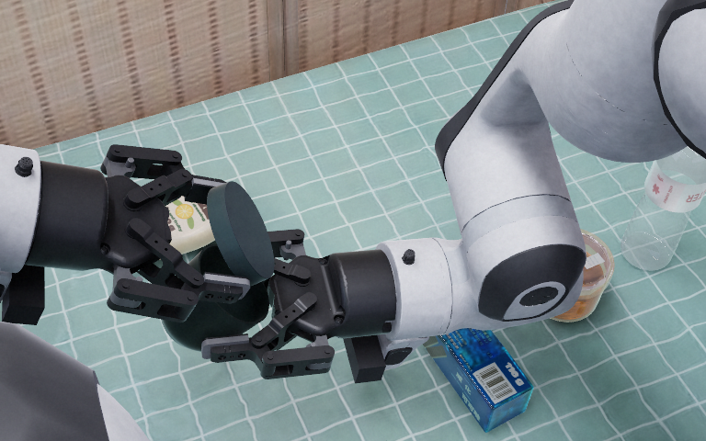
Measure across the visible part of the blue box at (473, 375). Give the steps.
True size ≈ 6.7 cm
Edges: (455, 389), (507, 351)
Size in pixels = sqrt((507 - 455)^2 + (389 - 351)^2) = 64 px
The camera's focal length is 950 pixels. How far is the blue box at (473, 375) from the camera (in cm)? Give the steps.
Depth = focal length * true size / size in pixels = 950 * 6.7 / 64 = 99.5 cm
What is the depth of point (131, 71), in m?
1.33
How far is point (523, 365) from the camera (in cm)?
98.7
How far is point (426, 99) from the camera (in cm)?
123.4
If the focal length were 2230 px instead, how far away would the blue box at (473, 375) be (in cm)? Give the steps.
Depth = focal length * true size / size in pixels = 2230 * 6.7 / 64 = 233.5 cm
